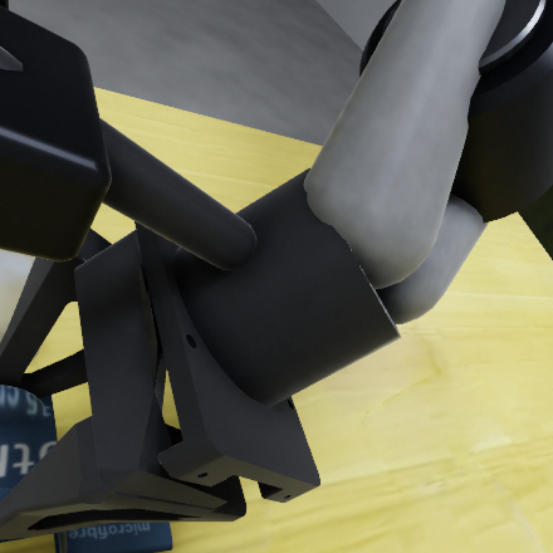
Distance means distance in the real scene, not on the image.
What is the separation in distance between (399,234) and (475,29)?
5.0 centimetres

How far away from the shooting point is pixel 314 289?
4.85 inches

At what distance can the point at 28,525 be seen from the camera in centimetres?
14.8

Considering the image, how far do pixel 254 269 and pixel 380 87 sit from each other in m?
0.053

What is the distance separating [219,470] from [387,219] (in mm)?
72

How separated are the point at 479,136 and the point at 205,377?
3.69 inches

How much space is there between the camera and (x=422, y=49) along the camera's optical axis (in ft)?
0.400

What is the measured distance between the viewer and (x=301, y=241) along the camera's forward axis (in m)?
0.125

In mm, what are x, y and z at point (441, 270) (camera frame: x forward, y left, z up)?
(141, -49, 1)

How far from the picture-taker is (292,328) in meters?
0.126

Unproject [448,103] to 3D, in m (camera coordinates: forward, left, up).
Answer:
(0.121, -0.042, 0.039)

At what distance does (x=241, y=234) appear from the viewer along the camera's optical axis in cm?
12.5

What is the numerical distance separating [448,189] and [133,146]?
2.97 inches

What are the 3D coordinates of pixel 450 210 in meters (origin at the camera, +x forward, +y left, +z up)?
(0.148, -0.053, 0.018)

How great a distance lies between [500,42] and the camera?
0.408 feet

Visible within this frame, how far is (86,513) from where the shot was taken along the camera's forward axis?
0.514 feet

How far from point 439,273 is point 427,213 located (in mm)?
25

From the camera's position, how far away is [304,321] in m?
0.126
